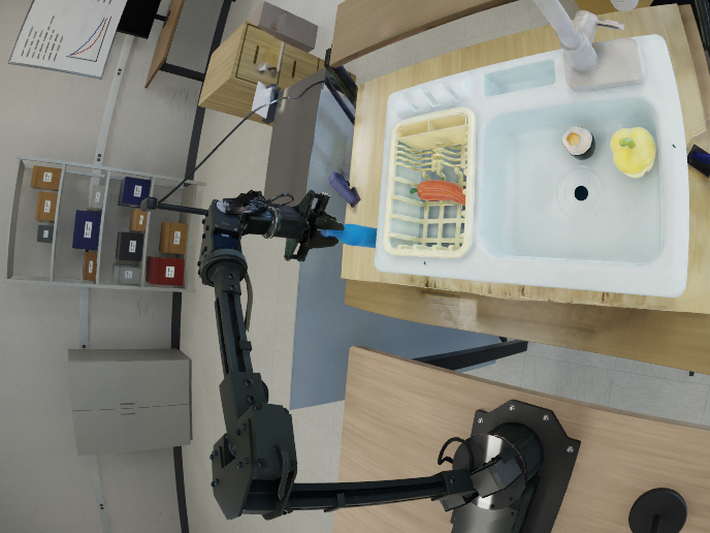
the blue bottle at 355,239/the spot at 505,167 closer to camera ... The spot at 505,167
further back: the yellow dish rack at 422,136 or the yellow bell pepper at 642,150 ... The yellow dish rack
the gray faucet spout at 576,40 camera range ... 28 cm
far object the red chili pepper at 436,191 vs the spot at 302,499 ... The red chili pepper at 436,191
